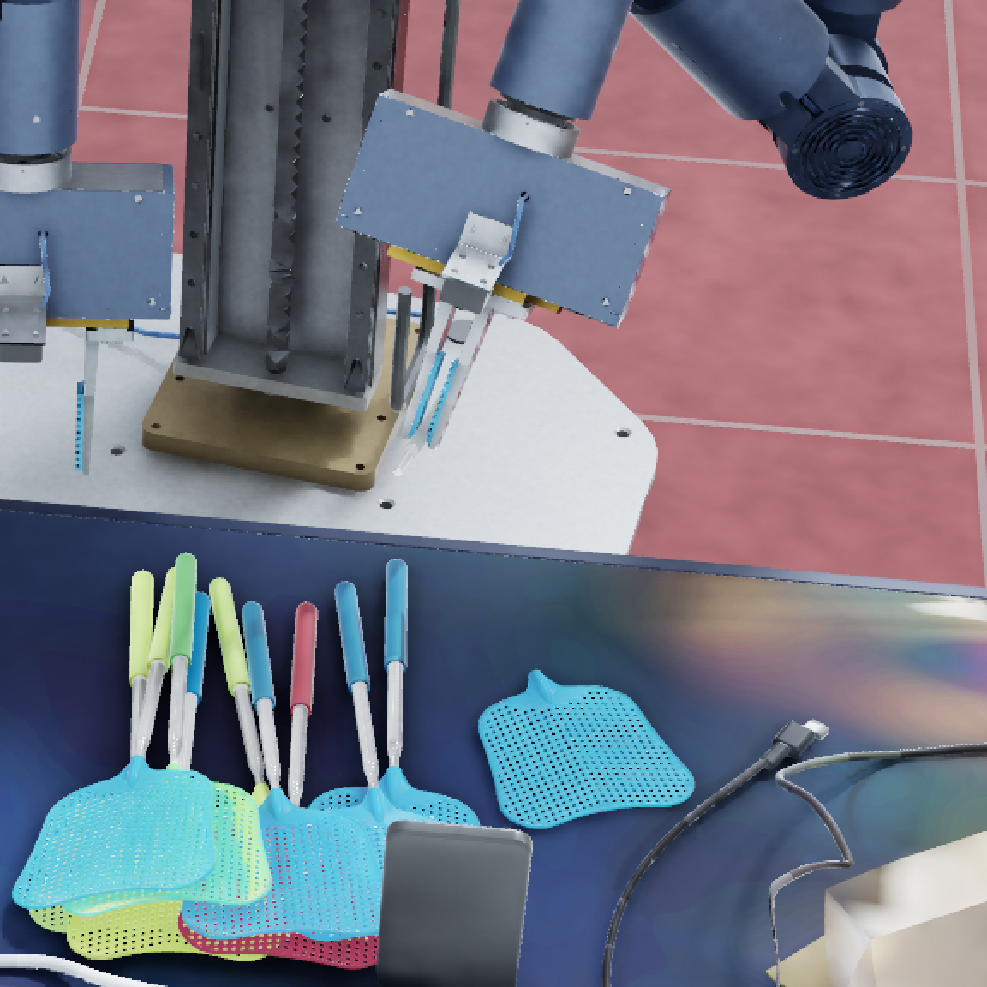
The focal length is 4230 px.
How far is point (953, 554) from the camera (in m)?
3.57
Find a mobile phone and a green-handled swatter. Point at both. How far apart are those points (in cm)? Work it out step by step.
Mobile phone: pixel (432, 885), depth ≈ 204.2 cm
Green-handled swatter: pixel (256, 823), depth ≈ 217.8 cm
Gap across the image ≈ 8.5 cm
Depth gap = 217.8 - 204.2 = 13.6 cm
Total distance = √(gap across the image² + depth gap²) = √(8.5² + 13.6²) = 16.0 cm
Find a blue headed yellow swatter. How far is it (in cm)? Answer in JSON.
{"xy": [124, 782], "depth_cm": 221.3}
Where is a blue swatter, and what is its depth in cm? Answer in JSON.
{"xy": [254, 638], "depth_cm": 232.2}
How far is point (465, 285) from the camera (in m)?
2.21
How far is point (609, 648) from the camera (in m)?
2.35
